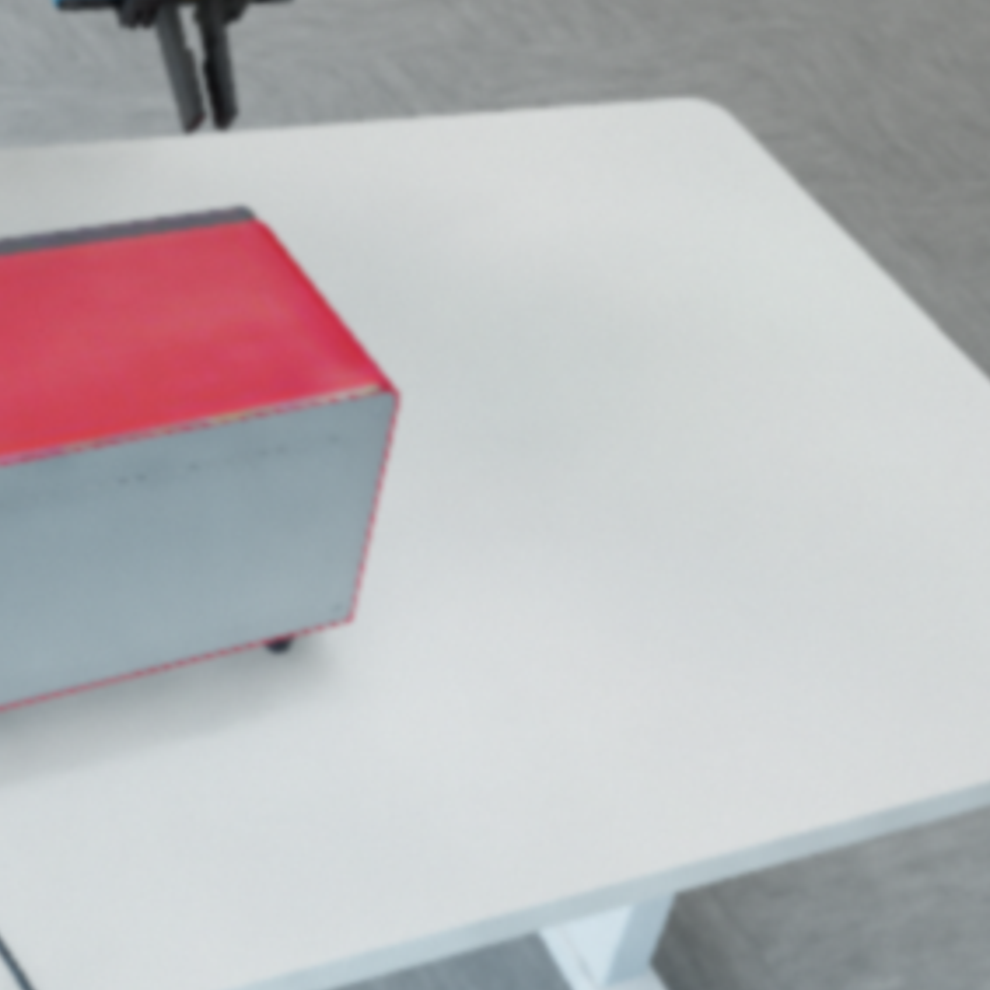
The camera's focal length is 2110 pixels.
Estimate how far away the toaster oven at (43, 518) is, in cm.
113.3
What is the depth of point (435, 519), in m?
1.346
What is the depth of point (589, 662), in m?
1.269
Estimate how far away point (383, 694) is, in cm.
121.5
